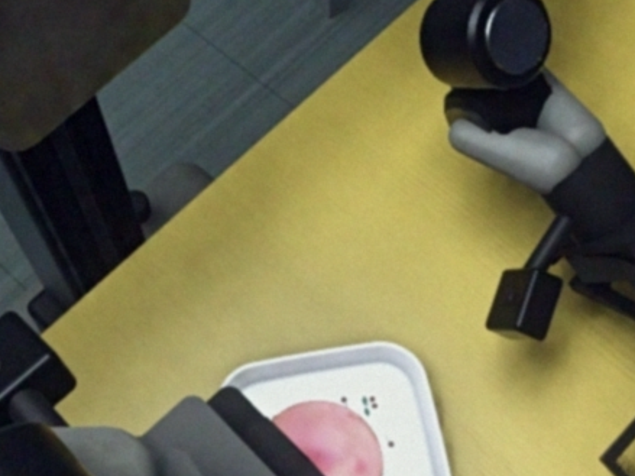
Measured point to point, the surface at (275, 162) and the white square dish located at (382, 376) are 19.2 cm apart.
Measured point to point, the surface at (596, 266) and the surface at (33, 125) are 36.6 cm apart.
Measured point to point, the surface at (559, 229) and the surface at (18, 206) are 52.5 cm apart.
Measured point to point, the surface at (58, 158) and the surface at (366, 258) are 31.1 cm apart.
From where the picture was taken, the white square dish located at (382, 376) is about 77.8 cm away.
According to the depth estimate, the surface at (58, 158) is 96.5 cm from the camera.
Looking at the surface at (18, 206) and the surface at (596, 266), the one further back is the surface at (18, 206).
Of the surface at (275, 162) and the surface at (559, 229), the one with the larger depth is the surface at (275, 162).
